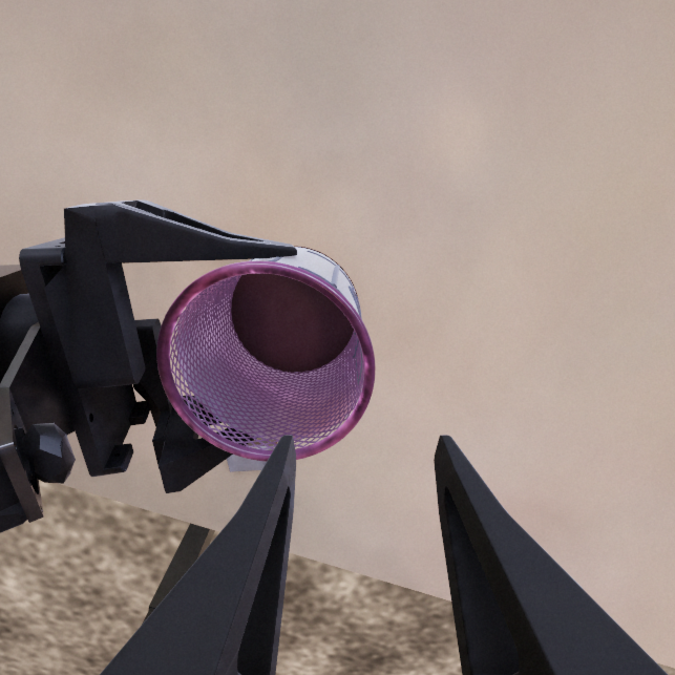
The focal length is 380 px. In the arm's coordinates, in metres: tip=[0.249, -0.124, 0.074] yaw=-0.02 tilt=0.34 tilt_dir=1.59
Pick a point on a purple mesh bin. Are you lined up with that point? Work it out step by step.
Purple mesh bin: pixel (294, 312)
Spot straight below the gripper: (363, 385)
Gap right in the picture ≈ -0.042 m
Gap up in the picture ≈ 0.005 m
Picture right, in the arm's axes = (cos(yaw), sin(yaw)) = (cos(-0.02), sin(-0.02)) = (1.000, -0.020)
Picture up, in the arm's axes = (-sin(yaw), cos(yaw)) = (0.020, 1.000)
Move = gap right × picture right + gap up × picture up = -0.042 × (1.000, -0.020) + 0.005 × (0.020, 1.000) = (-0.042, 0.006) m
Target = tip + move = (0.249, -0.124) + (-0.042, 0.006) = (0.207, -0.118) m
Length of the move = √((-0.042)² + 0.006²) = 0.042 m
Lined up (within 0.02 m)? 0.042 ≥ 0.02, so no
